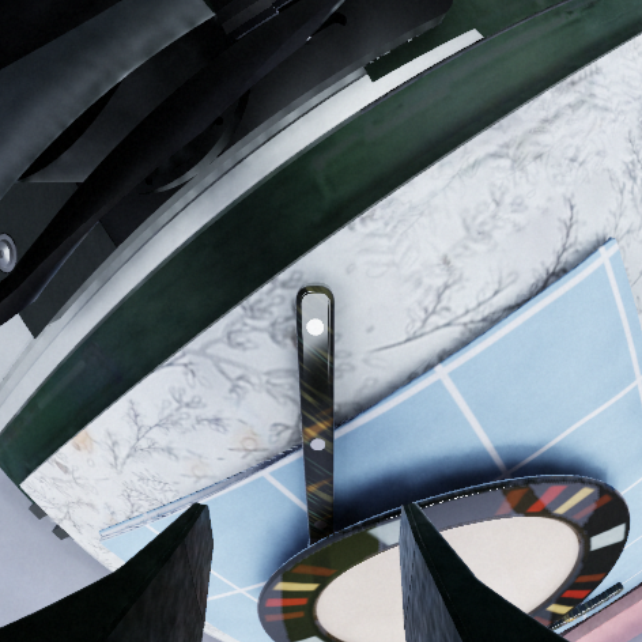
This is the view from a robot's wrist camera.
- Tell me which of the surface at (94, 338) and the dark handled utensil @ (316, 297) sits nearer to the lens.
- That would be the dark handled utensil @ (316, 297).
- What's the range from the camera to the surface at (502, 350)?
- The depth is 12.8cm.
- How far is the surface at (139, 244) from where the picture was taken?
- 14.2cm.
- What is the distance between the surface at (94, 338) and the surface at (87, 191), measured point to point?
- Looks like 13.4cm.
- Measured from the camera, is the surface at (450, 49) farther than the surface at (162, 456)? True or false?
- False
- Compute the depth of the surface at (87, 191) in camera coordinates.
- That's 4.3cm.
